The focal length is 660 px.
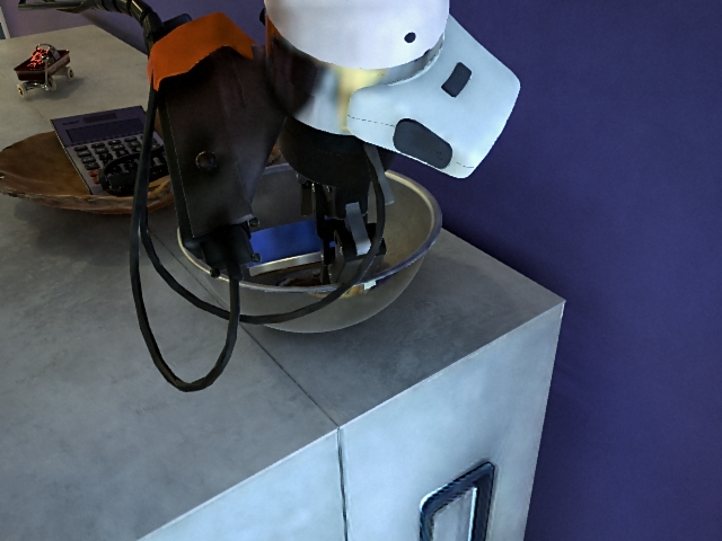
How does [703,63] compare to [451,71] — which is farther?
[703,63]

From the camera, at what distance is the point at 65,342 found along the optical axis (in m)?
0.506

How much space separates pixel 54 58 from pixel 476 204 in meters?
0.735

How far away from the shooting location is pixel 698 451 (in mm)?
525

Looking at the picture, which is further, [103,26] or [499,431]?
[103,26]

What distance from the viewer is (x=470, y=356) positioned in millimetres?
486

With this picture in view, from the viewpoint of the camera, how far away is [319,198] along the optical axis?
1.370ft

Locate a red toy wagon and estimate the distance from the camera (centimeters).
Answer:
[41, 76], 96.0 centimeters

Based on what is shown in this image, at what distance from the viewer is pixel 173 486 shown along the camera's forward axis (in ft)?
1.285

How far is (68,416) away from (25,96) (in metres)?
0.699

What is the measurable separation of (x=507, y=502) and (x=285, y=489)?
0.982 ft

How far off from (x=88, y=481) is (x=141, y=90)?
734 mm

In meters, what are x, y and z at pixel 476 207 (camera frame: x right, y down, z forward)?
(0.109, -0.059, 0.628)

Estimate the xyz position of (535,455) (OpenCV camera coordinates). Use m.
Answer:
(0.166, 0.177, 0.632)

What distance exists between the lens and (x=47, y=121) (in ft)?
2.944

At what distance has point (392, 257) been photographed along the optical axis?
55.6 centimetres

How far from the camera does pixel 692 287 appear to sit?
476 mm

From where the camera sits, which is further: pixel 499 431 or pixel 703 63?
pixel 499 431
